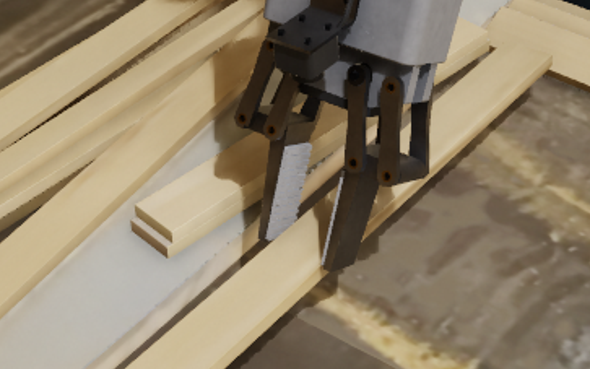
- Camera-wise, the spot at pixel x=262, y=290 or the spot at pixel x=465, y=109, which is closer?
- the spot at pixel x=262, y=290
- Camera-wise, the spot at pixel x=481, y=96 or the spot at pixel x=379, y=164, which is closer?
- the spot at pixel x=379, y=164
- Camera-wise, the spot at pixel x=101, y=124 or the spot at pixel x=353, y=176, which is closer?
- the spot at pixel x=353, y=176
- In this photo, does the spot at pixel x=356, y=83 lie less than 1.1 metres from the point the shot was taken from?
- yes
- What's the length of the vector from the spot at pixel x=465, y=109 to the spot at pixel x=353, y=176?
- 0.154 metres
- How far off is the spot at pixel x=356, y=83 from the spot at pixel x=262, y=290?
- 0.118 metres
